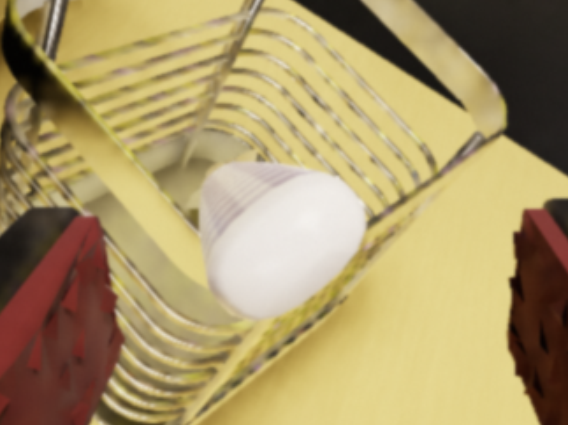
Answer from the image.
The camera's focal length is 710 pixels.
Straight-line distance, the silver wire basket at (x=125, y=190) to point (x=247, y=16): 0.092 m.
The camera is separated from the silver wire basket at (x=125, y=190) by 0.120 m.
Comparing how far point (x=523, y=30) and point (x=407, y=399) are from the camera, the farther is point (x=523, y=30).
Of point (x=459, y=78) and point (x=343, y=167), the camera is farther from point (x=343, y=167).
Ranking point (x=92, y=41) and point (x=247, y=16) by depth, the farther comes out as point (x=92, y=41).
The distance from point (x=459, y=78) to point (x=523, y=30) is 0.310 m.
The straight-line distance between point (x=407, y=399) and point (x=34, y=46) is 0.170 m.
